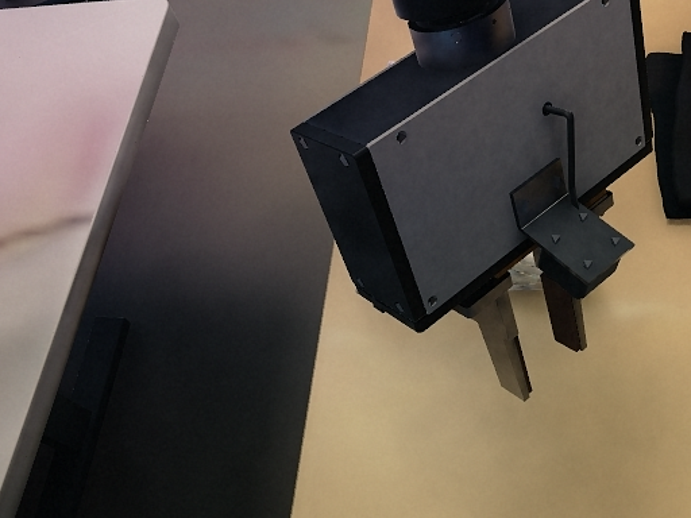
The spot at pixel (250, 266) appears at a camera distance of 62.0 inches.
The camera is separated from the spot at pixel (621, 467) by 21.4 inches.
The depth of the spot at pixel (244, 355) is 58.3 inches.
The range from the camera to the spot at pixel (290, 77) is 70.8 inches.
